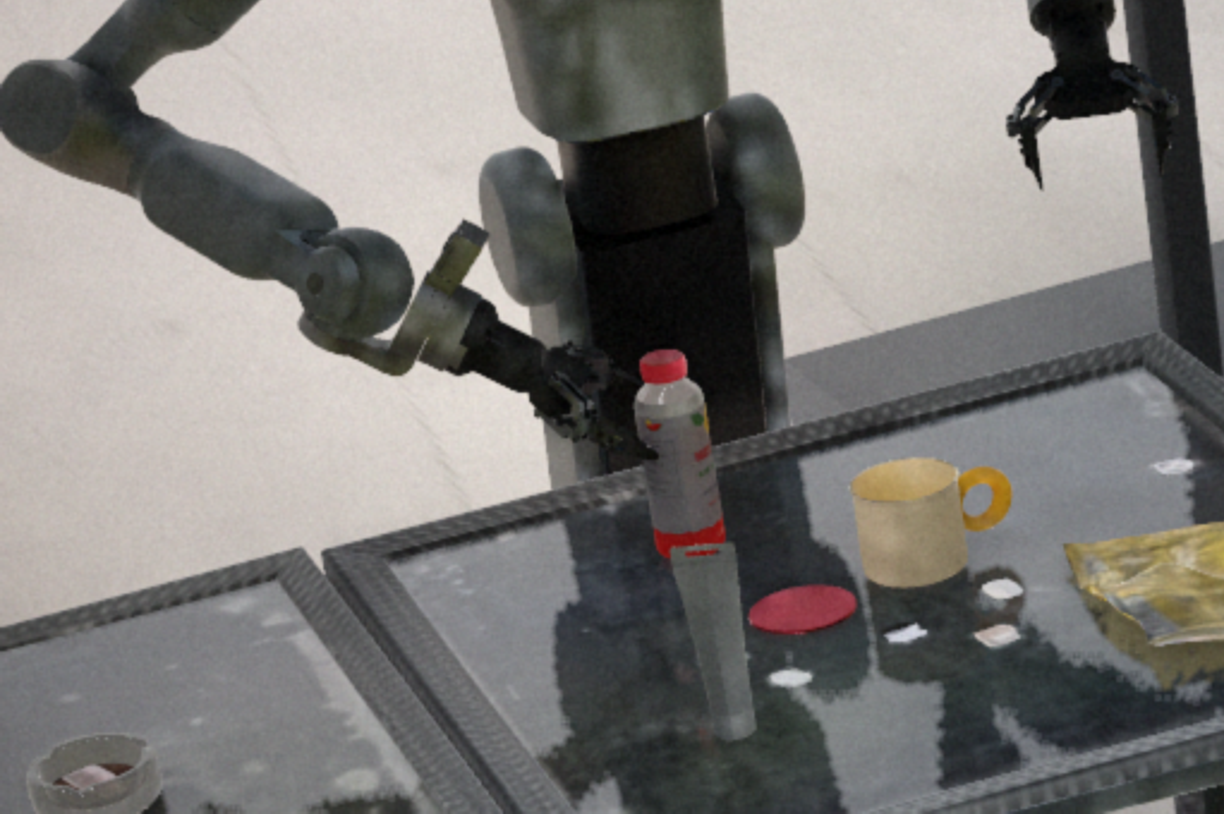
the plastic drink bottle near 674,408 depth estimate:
4.46 metres
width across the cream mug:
0.14 metres
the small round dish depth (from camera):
4.18 metres
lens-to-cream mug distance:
4.37 metres
